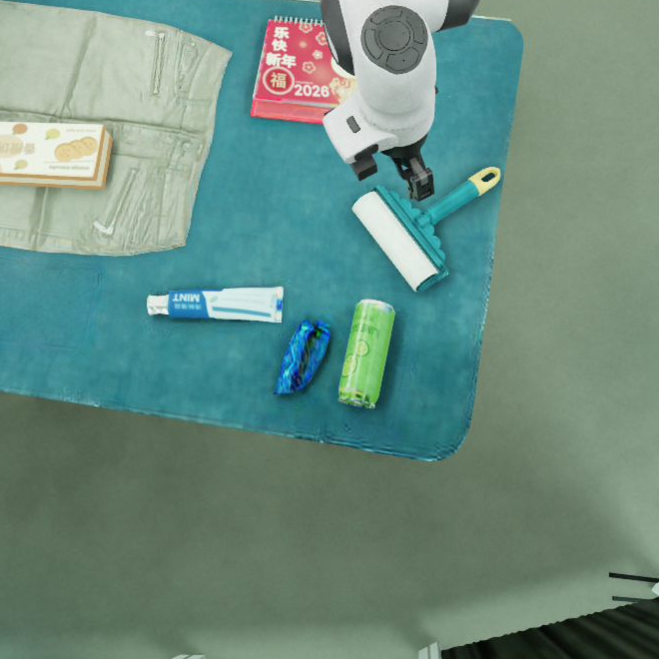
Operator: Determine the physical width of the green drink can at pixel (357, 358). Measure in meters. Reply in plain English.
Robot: 0.06 m
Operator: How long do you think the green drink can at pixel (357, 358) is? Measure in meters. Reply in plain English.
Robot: Estimated 0.15 m.
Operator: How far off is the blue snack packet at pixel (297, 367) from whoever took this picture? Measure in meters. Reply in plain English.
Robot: About 1.30 m.
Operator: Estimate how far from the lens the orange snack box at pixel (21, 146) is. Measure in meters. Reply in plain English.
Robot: Maybe 1.40 m.
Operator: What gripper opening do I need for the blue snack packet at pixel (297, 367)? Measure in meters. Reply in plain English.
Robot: It measures about 0.05 m.
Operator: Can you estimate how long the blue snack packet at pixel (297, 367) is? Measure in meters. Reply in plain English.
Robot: That's around 0.11 m.
